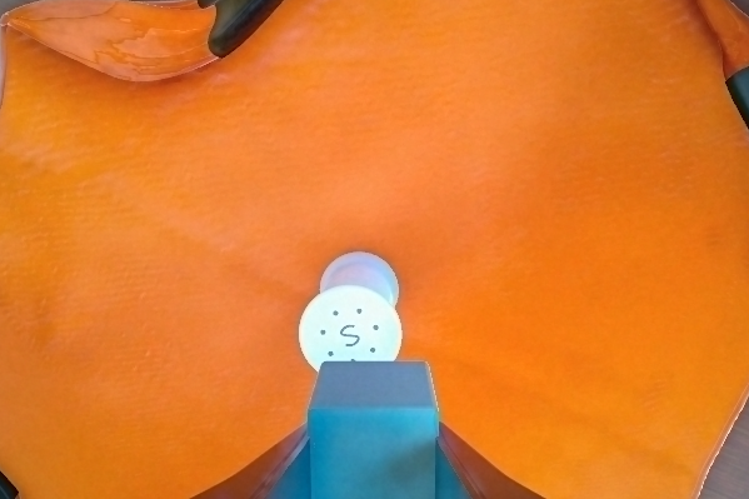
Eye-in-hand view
Seen from the wrist camera, the white spool shaped shaker near column 355, row 313 is offset from the fingertips by 0.005m to the left.
To be level with the white spool shaped shaker near column 355, row 313, the gripper must still advance 0.042m.
